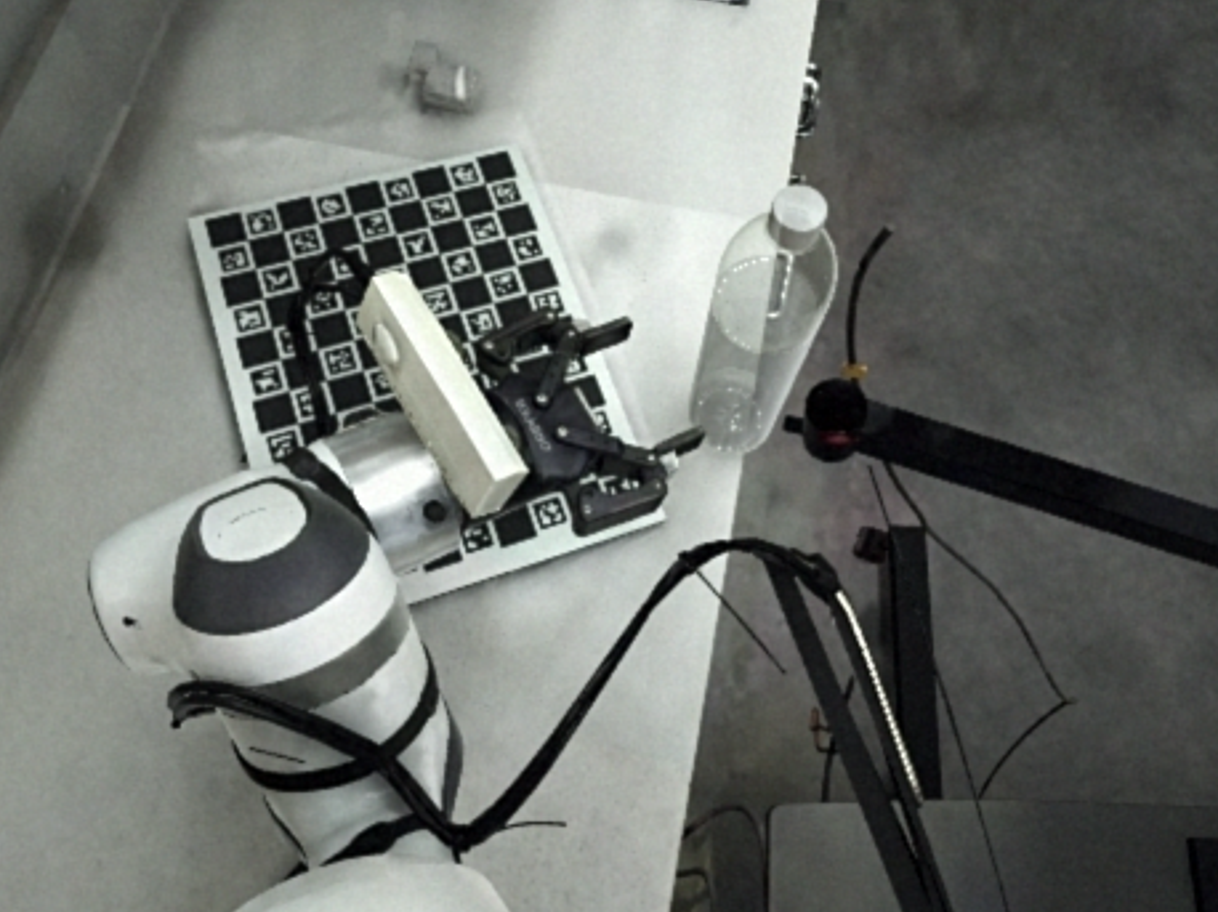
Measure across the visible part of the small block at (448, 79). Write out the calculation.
Actual span ≈ 7.3 cm
Endpoints: (407, 68), (480, 89)
Span in pixels = √((480 − 407)² + (89 − 68)²) = 76 px
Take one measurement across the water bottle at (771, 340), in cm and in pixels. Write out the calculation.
Actual span ≈ 7.0 cm
Endpoints: (707, 319), (808, 353)
Span in pixels = √((808 − 707)² + (353 − 319)²) = 107 px
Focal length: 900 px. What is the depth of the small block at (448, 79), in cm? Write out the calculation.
Distance = focal length × actual span / span in pixels = 900 × 7.3 / 76 = 86.4 cm
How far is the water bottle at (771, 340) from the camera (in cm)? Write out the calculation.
Distance = focal length × actual span / span in pixels = 900 × 7.0 / 107 = 58.9 cm
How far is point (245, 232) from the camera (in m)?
0.773
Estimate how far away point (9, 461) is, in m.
0.725
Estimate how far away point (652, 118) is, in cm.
85.5
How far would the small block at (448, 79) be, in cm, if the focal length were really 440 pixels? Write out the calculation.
Distance = focal length × actual span / span in pixels = 440 × 7.3 / 76 = 42.3 cm
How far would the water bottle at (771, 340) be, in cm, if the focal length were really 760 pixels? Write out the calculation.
Distance = focal length × actual span / span in pixels = 760 × 7.0 / 107 = 49.7 cm
